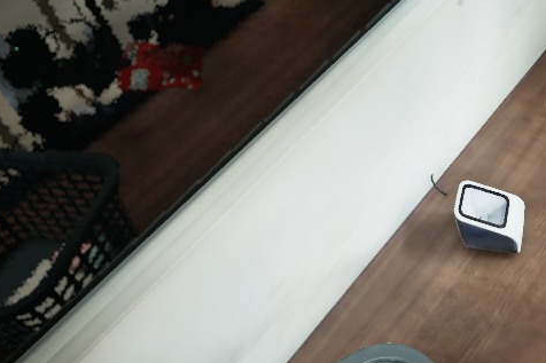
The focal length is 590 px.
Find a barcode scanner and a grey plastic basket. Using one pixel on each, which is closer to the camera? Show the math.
Barcode scanner: pixel (504, 215), depth ≈ 98.6 cm
Grey plastic basket: pixel (359, 362), depth ≈ 63.7 cm
Comparison: 63.7 < 98.6
Closer to the camera: grey plastic basket
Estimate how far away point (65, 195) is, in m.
0.584
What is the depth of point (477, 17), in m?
1.032
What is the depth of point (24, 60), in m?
0.506
